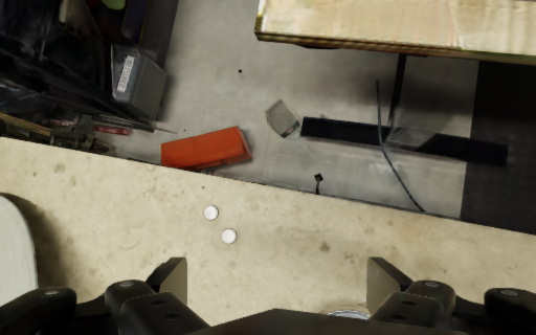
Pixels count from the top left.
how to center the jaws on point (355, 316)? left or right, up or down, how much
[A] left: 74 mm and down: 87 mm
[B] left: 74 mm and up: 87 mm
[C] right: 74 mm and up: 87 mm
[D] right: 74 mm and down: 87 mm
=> D
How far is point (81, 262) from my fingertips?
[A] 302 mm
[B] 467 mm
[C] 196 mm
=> A
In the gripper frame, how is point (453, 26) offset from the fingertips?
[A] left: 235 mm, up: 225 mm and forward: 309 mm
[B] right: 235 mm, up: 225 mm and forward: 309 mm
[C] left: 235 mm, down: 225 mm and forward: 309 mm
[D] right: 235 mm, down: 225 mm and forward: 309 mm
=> B
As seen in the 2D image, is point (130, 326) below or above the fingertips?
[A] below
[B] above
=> A
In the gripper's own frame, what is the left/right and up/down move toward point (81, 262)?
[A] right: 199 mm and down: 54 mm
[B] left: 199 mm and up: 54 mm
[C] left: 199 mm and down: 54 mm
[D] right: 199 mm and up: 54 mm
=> C
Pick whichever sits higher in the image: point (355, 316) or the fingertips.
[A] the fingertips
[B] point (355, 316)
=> A
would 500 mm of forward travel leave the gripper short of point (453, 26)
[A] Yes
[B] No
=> B
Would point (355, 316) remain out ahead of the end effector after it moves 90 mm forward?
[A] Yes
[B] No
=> A
